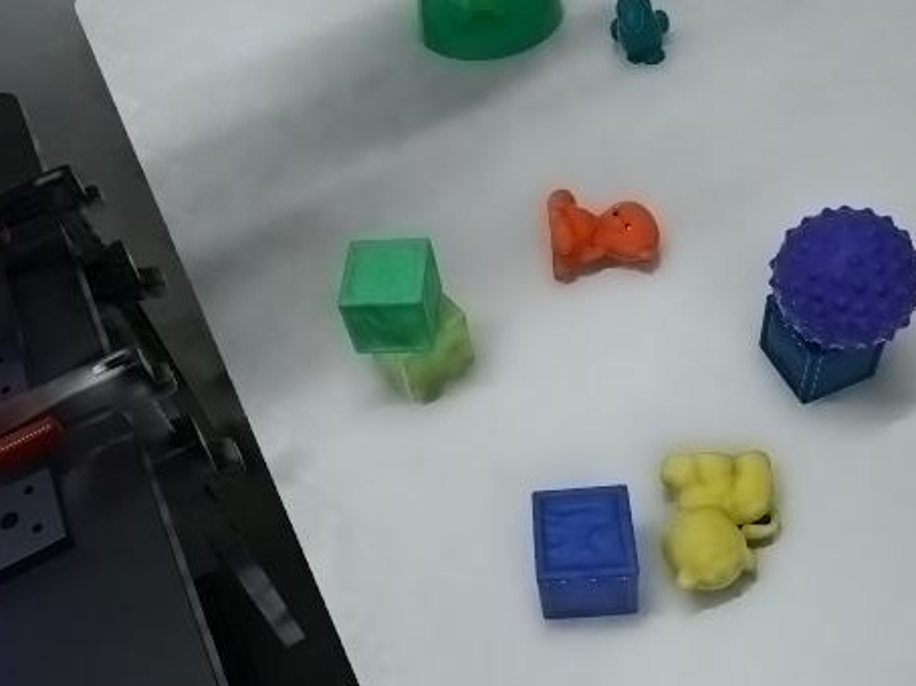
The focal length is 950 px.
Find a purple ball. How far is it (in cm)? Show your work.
Location: (874, 277)
Edge pixels: (847, 206), (847, 351)
Apparent span = 351 − 206 = 145 px
True span ≈ 8.4 cm
Distance from the camera = focal length × true span ÷ apparent span = 950 × 8.4 ÷ 145 = 55.0 cm
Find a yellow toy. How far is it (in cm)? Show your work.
Location: (721, 507)
Edge pixels: (718, 452), (722, 587)
Apparent span = √((722 − 718)² + (587 − 452)²) = 135 px
True span ≈ 7.8 cm
Distance from the camera = focal length × true span ÷ apparent span = 950 × 7.8 ÷ 135 = 54.9 cm
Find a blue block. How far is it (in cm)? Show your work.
Location: (592, 565)
Edge pixels: (581, 488), (590, 616)
Apparent span = √((590 − 581)² + (616 − 488)²) = 128 px
True span ≈ 7.3 cm
Distance from the camera = focal length × true span ÷ apparent span = 950 × 7.3 ÷ 128 = 54.2 cm
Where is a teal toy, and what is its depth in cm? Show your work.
Location: (634, 25)
Edge pixels: (615, 5), (665, 55)
Apparent span = √((665 − 615)² + (55 − 5)²) = 71 px
True span ≈ 6.8 cm
Distance from the camera = focal length × true span ÷ apparent span = 950 × 6.8 ÷ 71 = 91.0 cm
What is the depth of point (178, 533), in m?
0.622
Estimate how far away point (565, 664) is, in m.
0.529
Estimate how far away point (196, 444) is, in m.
0.572
